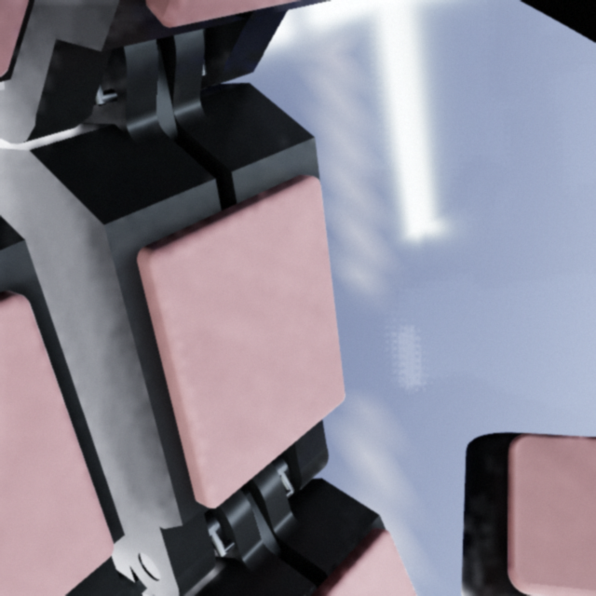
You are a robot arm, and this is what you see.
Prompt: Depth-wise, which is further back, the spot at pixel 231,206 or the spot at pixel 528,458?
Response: The spot at pixel 528,458 sits farther back.

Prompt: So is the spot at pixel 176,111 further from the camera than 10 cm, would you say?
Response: no

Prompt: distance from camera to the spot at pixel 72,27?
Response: 5.1 cm or so.

